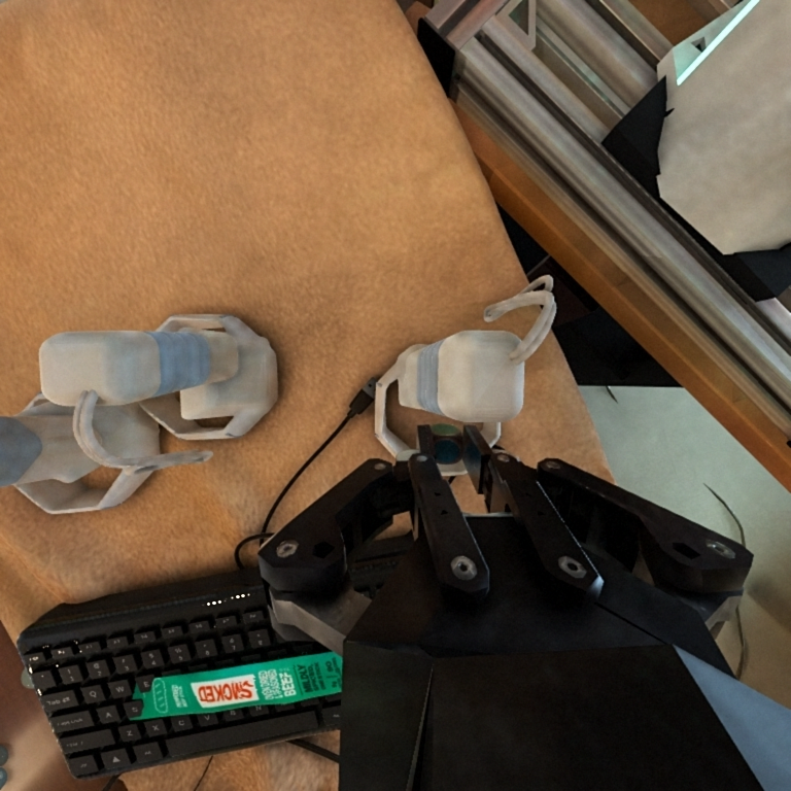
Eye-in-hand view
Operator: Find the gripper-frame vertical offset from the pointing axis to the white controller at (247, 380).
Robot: It's 2.8 centimeters up in the gripper's frame.
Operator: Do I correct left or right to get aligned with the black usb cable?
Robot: Hmm, left.
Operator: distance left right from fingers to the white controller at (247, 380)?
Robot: Something like 12.9 centimeters to the left.
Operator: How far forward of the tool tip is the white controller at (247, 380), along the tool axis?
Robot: 3.2 centimeters or so.
